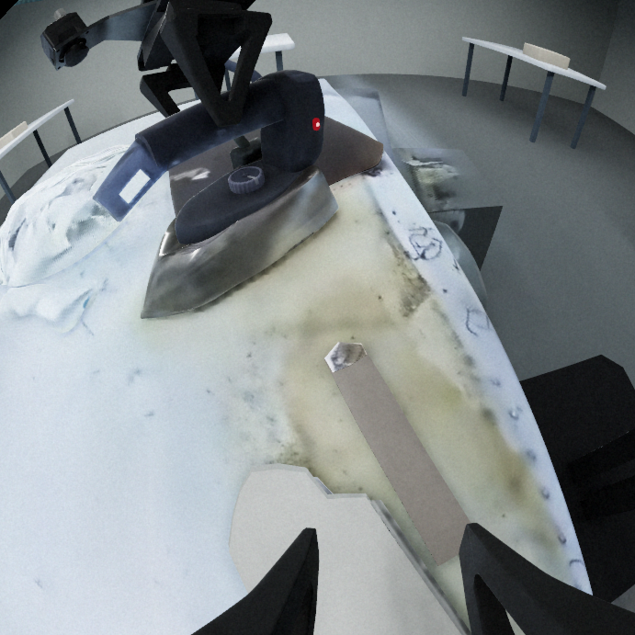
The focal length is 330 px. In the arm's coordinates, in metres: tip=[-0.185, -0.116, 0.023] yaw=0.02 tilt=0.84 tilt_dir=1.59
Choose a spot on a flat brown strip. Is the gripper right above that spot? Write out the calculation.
Flat brown strip: pixel (384, 422)
Going straight down, the gripper lands at: (377, 538)
Gap right in the image ≈ 0.004 m
Gap up in the image ≈ 0.061 m
Image right, in the arm's axes = (cos(yaw), sin(yaw)) = (cos(0.02), sin(0.02)) = (1.000, 0.020)
Image up, in the arm's axes = (-sin(yaw), cos(yaw)) = (-0.020, 1.000)
Move = gap right × image right + gap up × image up = 0.004 × (1.000, 0.020) + 0.061 × (-0.020, 1.000) = (0.003, 0.061) m
New position = tip + move = (-0.185, -0.116) + (0.003, 0.061) = (-0.182, -0.055) m
Length of the move = √(0.003² + 0.061²) = 0.061 m
Lined up (within 0.02 m)? 0.061 ≥ 0.02, so no
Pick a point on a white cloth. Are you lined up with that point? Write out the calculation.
White cloth: pixel (72, 304)
Going straight down, the gripper lands at: (377, 538)
Gap right in the image ≈ -0.254 m
Gap up in the image ≈ 0.137 m
Image right, in the arm's axes = (cos(yaw), sin(yaw)) = (cos(0.02), sin(0.02)) = (1.000, 0.020)
Image up, in the arm's axes = (-sin(yaw), cos(yaw)) = (-0.020, 1.000)
Move = gap right × image right + gap up × image up = -0.254 × (1.000, 0.020) + 0.137 × (-0.020, 1.000) = (-0.257, 0.132) m
New position = tip + move = (-0.185, -0.116) + (-0.257, 0.132) = (-0.442, 0.016) m
Length of the move = √((-0.257)² + 0.132²) = 0.289 m
Lined up (within 0.02 m)? 0.289 ≥ 0.02, so no
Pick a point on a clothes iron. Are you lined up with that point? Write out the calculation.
Clothes iron: pixel (215, 227)
Going straight down, the gripper lands at: (377, 538)
Gap right in the image ≈ -0.108 m
Gap up in the image ≈ 0.175 m
Image right, in the arm's axes = (cos(yaw), sin(yaw)) = (cos(0.02), sin(0.02)) = (1.000, 0.020)
Image up, in the arm's axes = (-sin(yaw), cos(yaw)) = (-0.020, 1.000)
Move = gap right × image right + gap up × image up = -0.108 × (1.000, 0.020) + 0.175 × (-0.020, 1.000) = (-0.112, 0.173) m
New position = tip + move = (-0.185, -0.116) + (-0.112, 0.173) = (-0.297, 0.057) m
Length of the move = √((-0.112)² + 0.173²) = 0.206 m
Lined up (within 0.02 m)? 0.206 ≥ 0.02, so no
